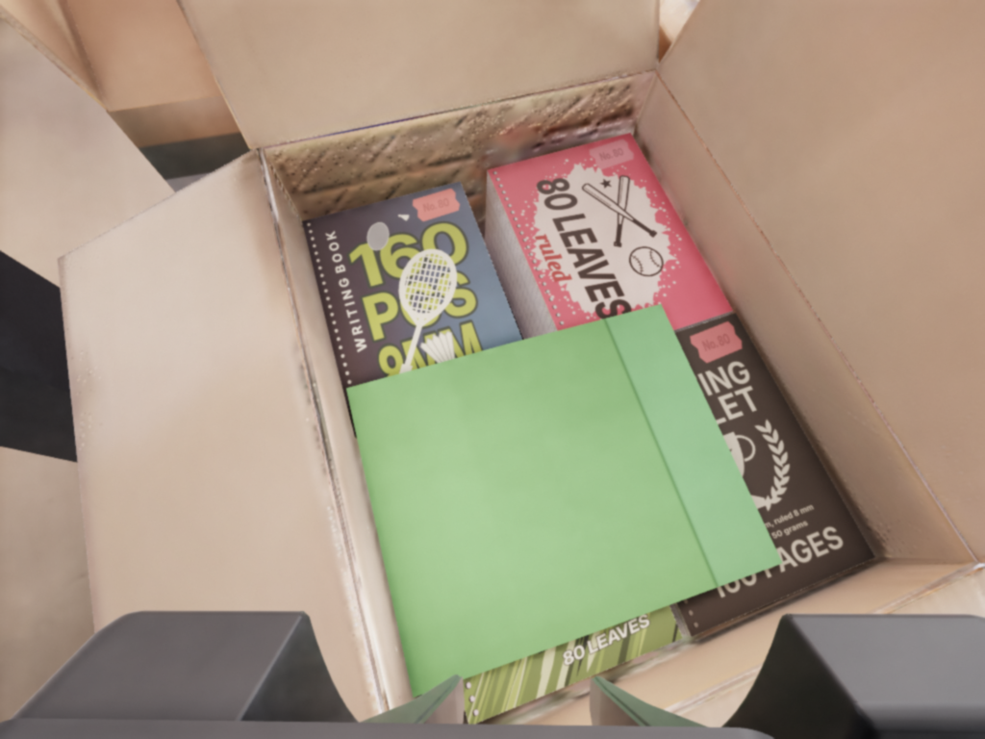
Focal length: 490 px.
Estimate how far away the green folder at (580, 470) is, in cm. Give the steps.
True size ≈ 25.9 cm
Edges: (380, 542), (716, 422)
Apparent size = √((716 - 380)² + (542 - 422)²) = 357 px
Distance = focal length × true size / apparent size = 490 × 25.9 / 357 = 35.5 cm
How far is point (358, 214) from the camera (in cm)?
42.7
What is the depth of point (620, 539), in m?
0.333
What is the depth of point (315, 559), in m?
0.266
